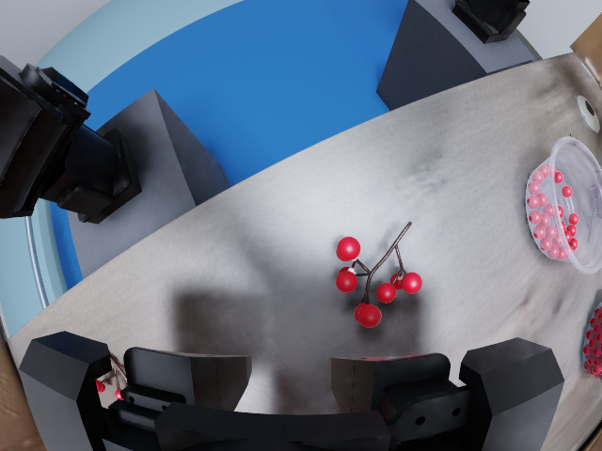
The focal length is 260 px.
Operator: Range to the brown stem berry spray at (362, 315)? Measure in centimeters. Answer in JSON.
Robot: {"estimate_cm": 14.1}
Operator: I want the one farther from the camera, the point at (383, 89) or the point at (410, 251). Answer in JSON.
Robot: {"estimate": "point at (383, 89)"}
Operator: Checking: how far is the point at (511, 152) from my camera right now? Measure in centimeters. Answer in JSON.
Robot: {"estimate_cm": 18.7}
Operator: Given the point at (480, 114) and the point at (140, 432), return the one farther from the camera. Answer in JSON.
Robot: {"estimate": "point at (480, 114)"}
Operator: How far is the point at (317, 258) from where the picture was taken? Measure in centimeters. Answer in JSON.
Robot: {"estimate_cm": 17.9}
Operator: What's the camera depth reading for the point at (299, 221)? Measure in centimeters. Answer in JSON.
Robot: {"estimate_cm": 18.3}
